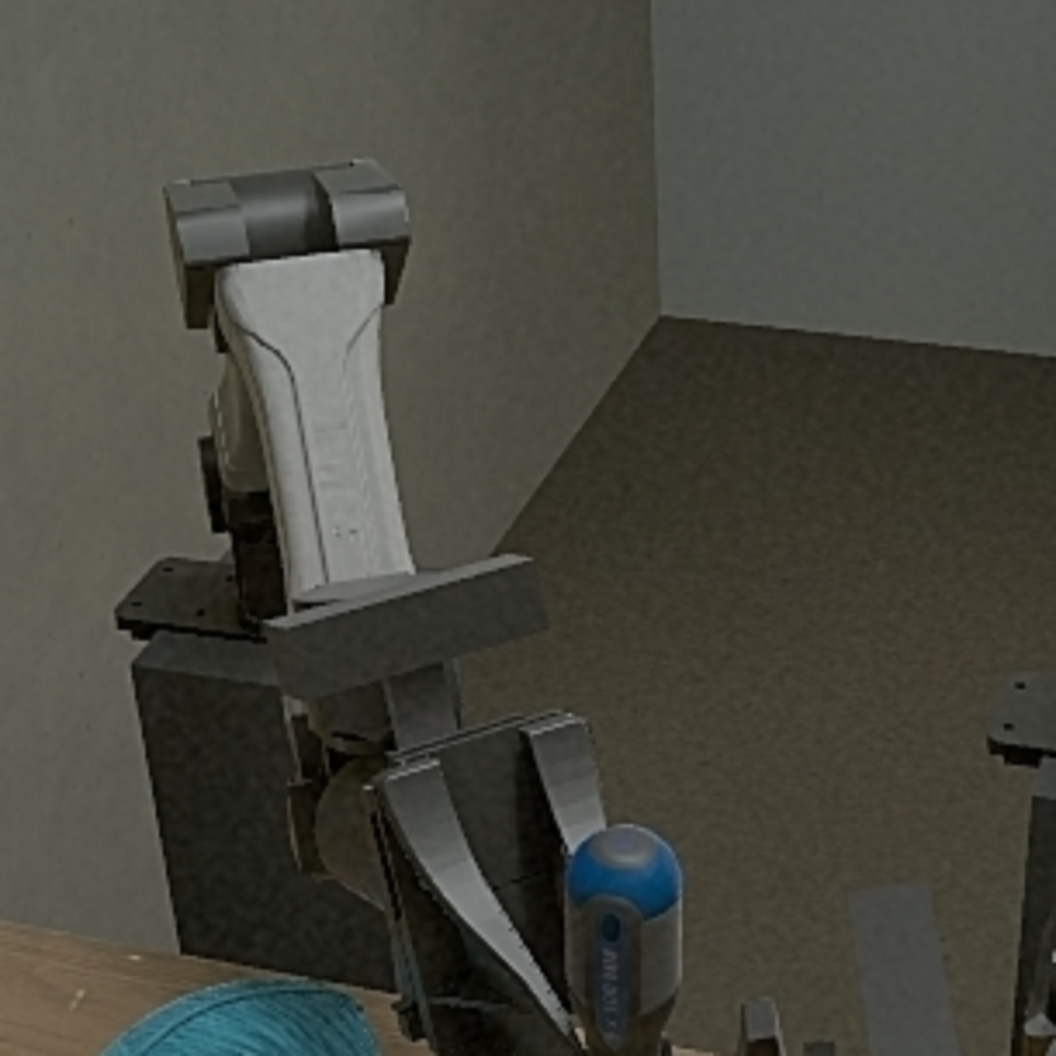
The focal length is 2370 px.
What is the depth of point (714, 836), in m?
2.616
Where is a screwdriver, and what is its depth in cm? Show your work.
Location: (614, 950)
Endpoints: (571, 1000), (674, 1000)
Size in pixels = 674 - 571 = 103 px
Real size ≈ 3.0 cm
Depth = focal length * real size / size in pixels = 2370 * 3.0 / 103 = 69.0 cm
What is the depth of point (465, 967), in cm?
77.4
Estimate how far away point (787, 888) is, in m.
2.537
